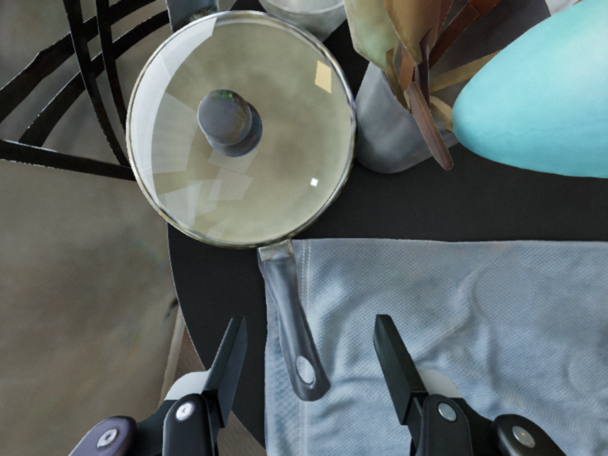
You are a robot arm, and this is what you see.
If you measured straight from the wooden utensil at column 442, row 153 to the frying pan at column 292, row 313 with a ruler, what would you get? Measure in millimeters. Format: JSON
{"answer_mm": 212}
Depth ordering question: the frying pan at column 292, row 313 in front of the wooden utensil at column 442, row 153 relative to the camera? Format: JSON
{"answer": false}
How far into the scene is the spot at pixel column 72, row 359, counting from the camera? Measure in millimeters. Format: JSON
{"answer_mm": 556}
The spot at pixel column 33, row 355 — depth? Measure in millimeters. Format: JSON
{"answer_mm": 465}
What's the distance from my viewpoint to the spot at pixel column 603, row 137? Measure in millimeters. Format: JSON
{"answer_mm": 66}
Distance from camera: which is greater, the spot at pixel column 134, row 354 or the spot at pixel column 370, row 207? Format: JSON
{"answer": "spot at pixel column 134, row 354"}
what is distance of the spot at pixel column 606, row 210 to the camera
Measure in millimeters. Format: JSON
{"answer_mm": 307}
